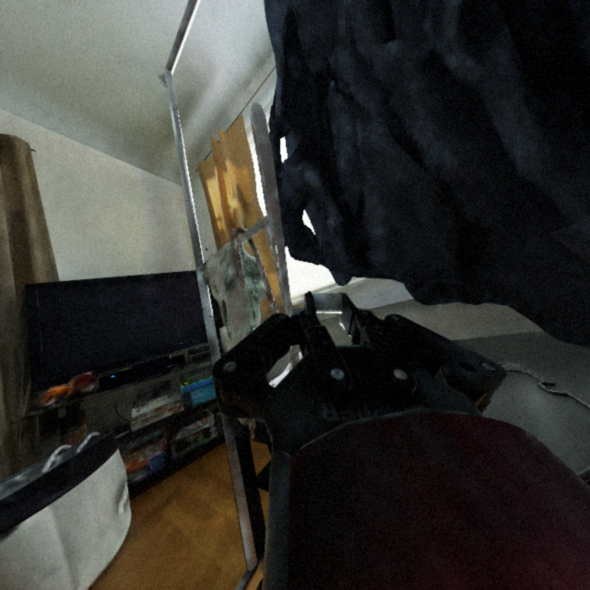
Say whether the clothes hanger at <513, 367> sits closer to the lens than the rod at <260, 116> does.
No

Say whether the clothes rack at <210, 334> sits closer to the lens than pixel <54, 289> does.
Yes

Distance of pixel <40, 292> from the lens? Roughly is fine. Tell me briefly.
The range from the camera to pixel <40, 292> is 103 cm.

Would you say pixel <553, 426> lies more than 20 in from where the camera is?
No

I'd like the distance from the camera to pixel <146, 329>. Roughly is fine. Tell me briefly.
In camera coordinates, pixel <146, 329> has a depth of 124 cm.

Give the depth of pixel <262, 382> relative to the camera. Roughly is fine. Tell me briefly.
In this image, the depth of pixel <262, 382> is roughly 8 cm.

